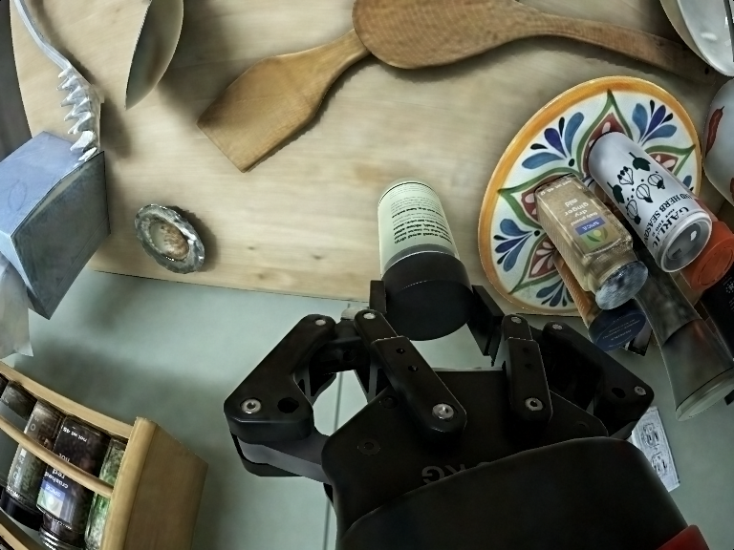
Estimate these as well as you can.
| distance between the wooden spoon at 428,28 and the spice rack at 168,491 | 0.332 meters. |
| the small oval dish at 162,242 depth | 0.287 meters. |
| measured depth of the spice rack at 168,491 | 0.138 meters. |
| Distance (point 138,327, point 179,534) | 0.231 meters. |
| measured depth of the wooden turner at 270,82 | 0.182 meters. |
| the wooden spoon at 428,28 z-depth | 0.151 meters. |
